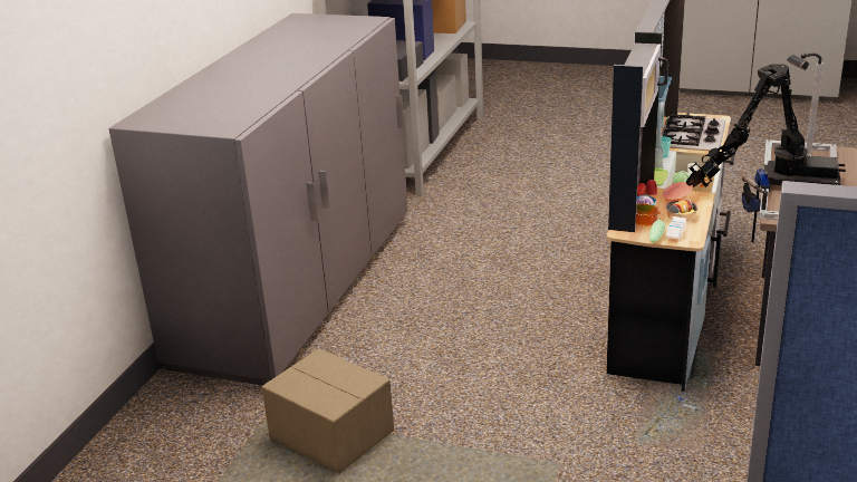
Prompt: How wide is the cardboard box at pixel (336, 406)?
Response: 38 centimeters

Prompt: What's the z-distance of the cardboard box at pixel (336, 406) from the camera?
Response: 298 centimeters

